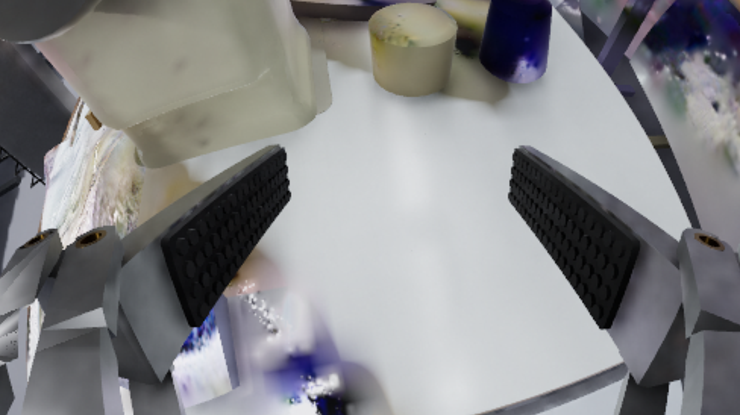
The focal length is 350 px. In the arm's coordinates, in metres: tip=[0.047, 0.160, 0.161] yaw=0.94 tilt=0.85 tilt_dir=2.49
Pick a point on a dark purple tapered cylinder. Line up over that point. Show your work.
Dark purple tapered cylinder: pixel (517, 34)
Where the gripper would land: (396, 241)
Gap right in the picture ~ 0.085 m
Gap up in the picture ~ 0.138 m
Picture right, in the arm's axes = (cos(yaw), sin(yaw)) = (cos(0.94), sin(0.94)) = (0.590, 0.808)
Picture up, in the arm's axes = (-sin(yaw), cos(yaw)) = (-0.808, 0.590)
Move = gap right * picture right + gap up * picture up = 0.085 * (0.590, 0.808) + 0.138 * (-0.808, 0.590) = (-0.061, 0.150) m
Target = tip + move = (0.047, 0.160) + (-0.061, 0.150) = (-0.014, 0.310) m
Distance to move = sqrt((-0.061)**2 + 0.150**2) = 0.162 m
Lined up to begin with (within 0.02 m)? 0.162 >= 0.02, so no
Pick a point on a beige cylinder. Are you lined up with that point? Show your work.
Beige cylinder: pixel (417, 50)
Where the gripper would land: (396, 241)
Gap right in the picture ~ 0.013 m
Gap up in the picture ~ 0.110 m
Picture right, in the arm's axes = (cos(yaw), sin(yaw)) = (cos(0.94), sin(0.94)) = (0.590, 0.808)
Picture up, in the arm's axes = (-sin(yaw), cos(yaw)) = (-0.808, 0.590)
Move = gap right * picture right + gap up * picture up = 0.013 * (0.590, 0.808) + 0.110 * (-0.808, 0.590) = (-0.081, 0.075) m
Target = tip + move = (0.047, 0.160) + (-0.081, 0.075) = (-0.034, 0.235) m
Distance to move = sqrt((-0.081)**2 + 0.075**2) = 0.110 m
Lined up (within 0.02 m)? 0.110 >= 0.02, so no
